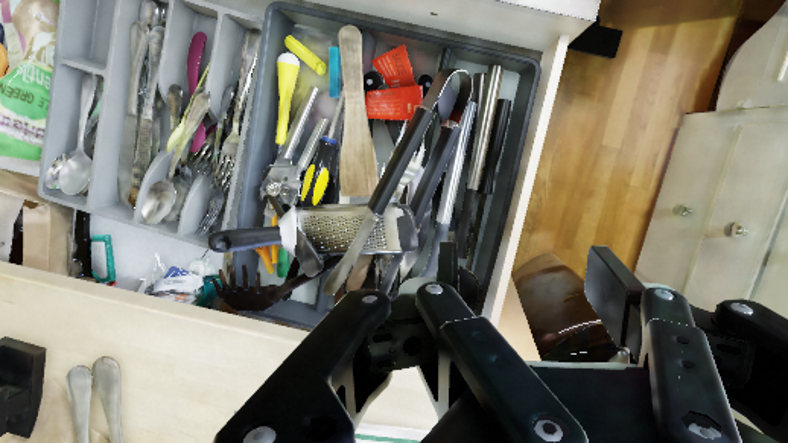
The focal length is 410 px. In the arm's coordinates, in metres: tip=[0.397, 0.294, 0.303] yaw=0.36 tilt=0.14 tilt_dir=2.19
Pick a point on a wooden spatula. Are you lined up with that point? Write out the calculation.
Wooden spatula: pixel (364, 180)
Going straight down, the gripper lands at: (479, 175)
Gap right in the image ≈ -0.148 m
Gap up in the image ≈ -0.010 m
Image right, in the arm's axes = (cos(yaw), sin(yaw)) = (cos(0.36), sin(0.36)) = (0.936, 0.352)
Image up, in the arm's axes = (-sin(yaw), cos(yaw)) = (-0.352, 0.936)
Move = gap right * image right + gap up * image up = -0.148 * (0.936, 0.352) + (-0.010) * (-0.352, 0.936) = (-0.135, -0.061) m
Target = tip + move = (0.397, 0.294) + (-0.135, -0.061) = (0.262, 0.233) m
Length of the move = sqrt((-0.135)^2 + (-0.061)^2) = 0.148 m
Lined up (within 0.02 m)? 0.148 >= 0.02, so no
